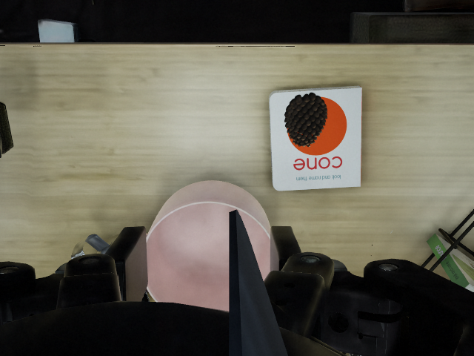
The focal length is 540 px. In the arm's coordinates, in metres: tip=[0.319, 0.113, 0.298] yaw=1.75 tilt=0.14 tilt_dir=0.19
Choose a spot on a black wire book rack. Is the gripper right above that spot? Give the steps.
Black wire book rack: pixel (444, 233)
Going straight down, the gripper lands at: (227, 88)
Offset right in the image ~ 0.224 m
Offset up in the image ~ -0.145 m
Image right, in the arm's axes = (cos(yaw), sin(yaw)) = (cos(1.75), sin(1.75)) = (-0.178, 0.984)
Image up, in the arm's axes = (-sin(yaw), cos(yaw)) = (-0.984, -0.178)
Move = offset right * image right + offset up * image up = 0.224 * (-0.178, 0.984) + (-0.145) * (-0.984, -0.178) = (0.103, 0.246) m
Goal = tip + move = (0.319, 0.113) + (0.103, 0.246) = (0.422, 0.359) m
Distance to move = sqrt(0.103**2 + 0.246**2) = 0.267 m
Lined up (within 0.02 m)? 0.267 >= 0.02, so no
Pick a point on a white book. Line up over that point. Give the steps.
White book: pixel (303, 157)
Going straight down, the gripper lands at: (227, 88)
Offset right in the image ~ 0.076 m
Offset up in the image ~ -0.067 m
Image right, in the arm's axes = (cos(yaw), sin(yaw)) = (cos(1.75), sin(1.75)) = (-0.178, 0.984)
Image up, in the arm's axes = (-sin(yaw), cos(yaw)) = (-0.984, -0.178)
Move = offset right * image right + offset up * image up = 0.076 * (-0.178, 0.984) + (-0.067) * (-0.984, -0.178) = (0.052, 0.087) m
Goal = tip + move = (0.319, 0.113) + (0.052, 0.087) = (0.371, 0.200) m
Distance to move = sqrt(0.052**2 + 0.087**2) = 0.101 m
Already lined up (within 0.02 m)? 0.101 >= 0.02, so no
